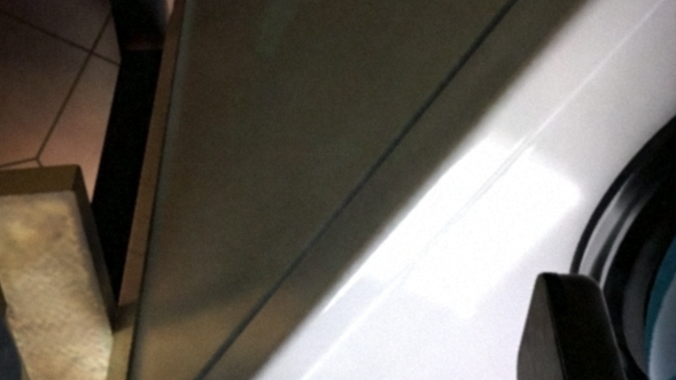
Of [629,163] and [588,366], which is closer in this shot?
[588,366]

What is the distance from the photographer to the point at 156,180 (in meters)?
0.691

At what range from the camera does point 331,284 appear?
33.8 cm

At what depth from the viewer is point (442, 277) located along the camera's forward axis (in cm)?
34.2

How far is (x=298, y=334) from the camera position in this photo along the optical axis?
0.351 metres

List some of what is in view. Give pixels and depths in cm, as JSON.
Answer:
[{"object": "oven door", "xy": [125, 320], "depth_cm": 59.5}]

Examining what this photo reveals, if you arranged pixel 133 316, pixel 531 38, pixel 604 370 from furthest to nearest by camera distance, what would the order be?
pixel 133 316 → pixel 531 38 → pixel 604 370

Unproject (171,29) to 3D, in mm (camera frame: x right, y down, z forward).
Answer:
(-178, -171, 910)

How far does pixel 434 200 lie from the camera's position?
1.009 ft

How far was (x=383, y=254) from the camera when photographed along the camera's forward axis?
32.4 cm

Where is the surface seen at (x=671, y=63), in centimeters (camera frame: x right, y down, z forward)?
(11.0, -4.2, 28.3)

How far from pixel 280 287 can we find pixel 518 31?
0.521ft

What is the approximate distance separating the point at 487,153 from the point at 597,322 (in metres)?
0.208

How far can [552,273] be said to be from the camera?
96mm

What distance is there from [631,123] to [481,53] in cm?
5.7

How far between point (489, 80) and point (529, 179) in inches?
1.68

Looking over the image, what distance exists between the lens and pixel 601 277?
1.117 feet

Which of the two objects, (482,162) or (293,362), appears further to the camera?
(293,362)
